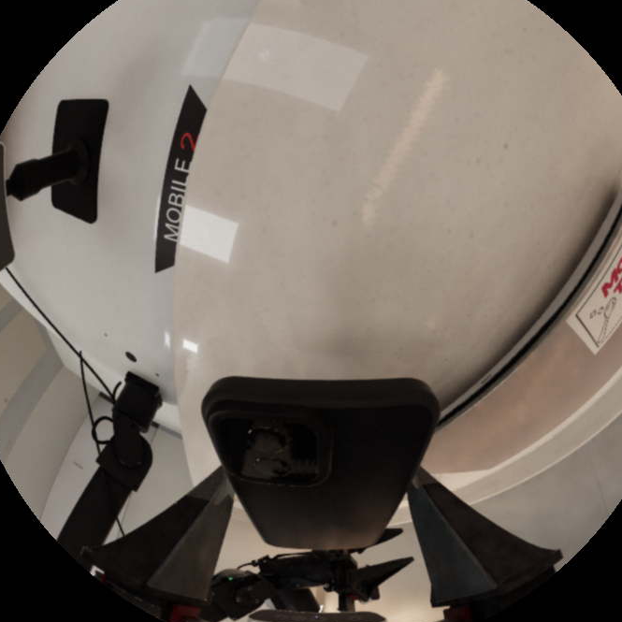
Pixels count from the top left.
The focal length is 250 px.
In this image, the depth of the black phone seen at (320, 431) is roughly 6.8 centimeters.
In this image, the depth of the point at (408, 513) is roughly 51.0 centimeters.
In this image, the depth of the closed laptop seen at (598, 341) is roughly 9.3 centimeters.
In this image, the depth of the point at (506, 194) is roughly 7.8 centimeters.
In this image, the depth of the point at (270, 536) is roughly 11.4 centimeters.
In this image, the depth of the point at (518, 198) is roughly 7.7 centimeters.
